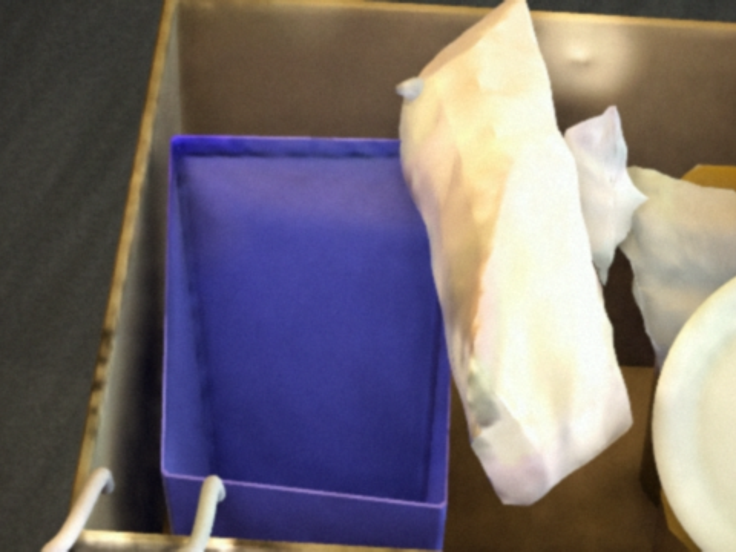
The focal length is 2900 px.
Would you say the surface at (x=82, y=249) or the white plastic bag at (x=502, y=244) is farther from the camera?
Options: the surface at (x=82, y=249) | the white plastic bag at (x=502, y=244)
the surface at (x=82, y=249)
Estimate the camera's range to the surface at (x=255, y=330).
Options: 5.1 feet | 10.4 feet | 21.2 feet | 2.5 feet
5.1 feet
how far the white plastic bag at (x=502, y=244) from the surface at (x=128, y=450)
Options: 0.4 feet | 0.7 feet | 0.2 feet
0.7 feet
